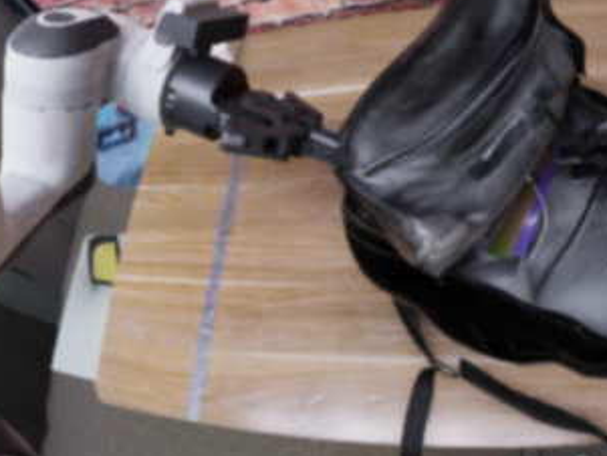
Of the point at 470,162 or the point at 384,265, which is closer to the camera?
the point at 470,162

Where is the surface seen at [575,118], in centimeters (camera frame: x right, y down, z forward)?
(32.8, -13.2, 57.6)

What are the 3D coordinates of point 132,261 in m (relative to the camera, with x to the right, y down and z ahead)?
(-0.309, 0.062, 0.926)

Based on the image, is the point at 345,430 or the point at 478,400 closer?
the point at 478,400

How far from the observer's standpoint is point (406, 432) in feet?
2.092

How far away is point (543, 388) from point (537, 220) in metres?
0.215

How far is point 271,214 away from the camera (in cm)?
84.6

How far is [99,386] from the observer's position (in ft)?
2.808

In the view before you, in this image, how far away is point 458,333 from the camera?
617 millimetres

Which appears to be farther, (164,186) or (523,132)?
(164,186)

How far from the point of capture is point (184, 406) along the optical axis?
0.780 meters

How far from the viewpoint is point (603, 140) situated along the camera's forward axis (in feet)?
1.580

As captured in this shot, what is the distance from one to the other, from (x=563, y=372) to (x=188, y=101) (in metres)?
0.528

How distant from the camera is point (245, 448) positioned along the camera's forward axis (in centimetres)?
162.4

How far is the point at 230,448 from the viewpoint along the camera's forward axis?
1.642 m

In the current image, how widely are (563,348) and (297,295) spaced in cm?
38.1

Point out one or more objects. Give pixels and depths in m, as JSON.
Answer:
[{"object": "black backpack", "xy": [410, 128], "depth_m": 0.438}]

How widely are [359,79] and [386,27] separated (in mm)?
124
